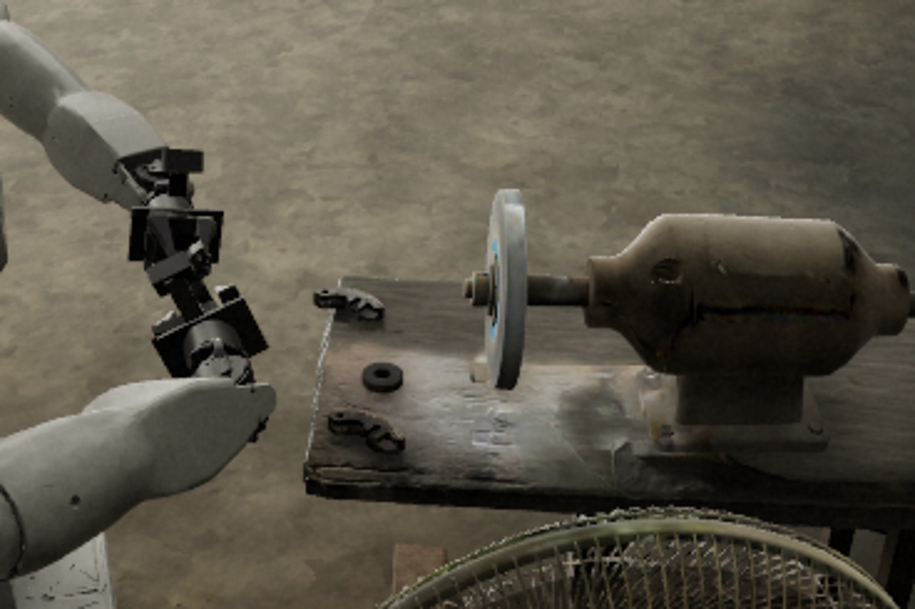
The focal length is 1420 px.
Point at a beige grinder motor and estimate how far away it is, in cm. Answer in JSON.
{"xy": [729, 304], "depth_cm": 140.0}
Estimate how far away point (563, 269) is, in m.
2.728
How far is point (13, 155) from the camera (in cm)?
310.2
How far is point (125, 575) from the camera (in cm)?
201.4
